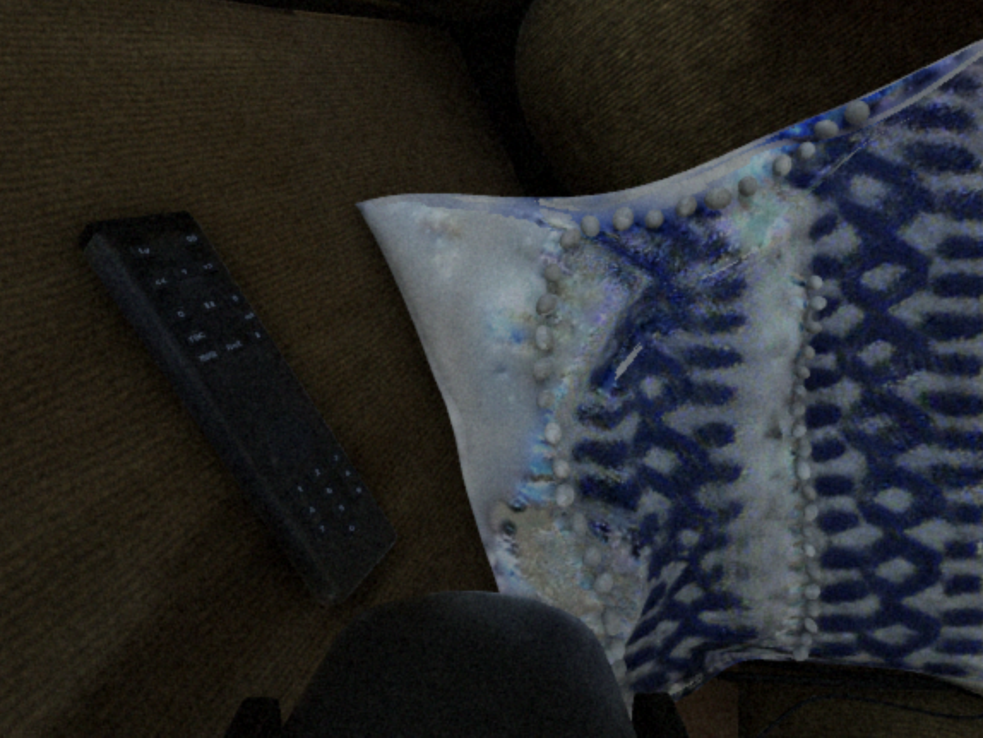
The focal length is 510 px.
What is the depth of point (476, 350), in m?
0.29
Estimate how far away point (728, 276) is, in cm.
26.9
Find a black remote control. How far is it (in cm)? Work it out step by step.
Location: (310, 509)
Edges: (126, 217), (366, 576)
Apparent size = sqrt((366 - 126)^2 + (576 - 217)^2) = 432 px
Physical size: about 17.7 cm
Depth = focal length * physical size / apparent size = 510 * 17.7 / 432 = 20.9 cm
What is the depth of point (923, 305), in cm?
27.9
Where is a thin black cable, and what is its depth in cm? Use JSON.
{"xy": [797, 668], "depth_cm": 34.4}
